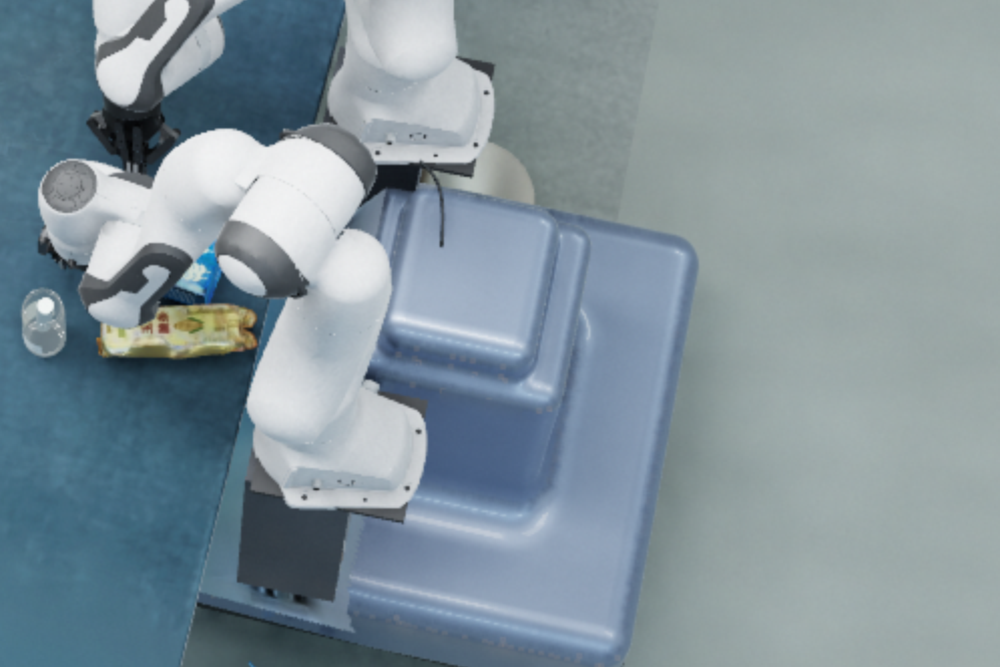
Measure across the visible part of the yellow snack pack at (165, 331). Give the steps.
Real size ~ 18.6 cm
Edges: (100, 335), (242, 328)
Apparent size = sqrt((242 - 100)**2 + (335 - 328)**2) = 142 px
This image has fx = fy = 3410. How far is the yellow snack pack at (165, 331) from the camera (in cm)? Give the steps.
Depth = focal length * real size / apparent size = 3410 * 18.6 / 142 = 446.7 cm
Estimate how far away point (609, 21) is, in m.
5.52
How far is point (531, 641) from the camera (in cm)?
482.9
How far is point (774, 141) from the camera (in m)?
5.45
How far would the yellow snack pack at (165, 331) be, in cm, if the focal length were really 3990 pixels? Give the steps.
Depth = focal length * real size / apparent size = 3990 * 18.6 / 142 = 522.6 cm
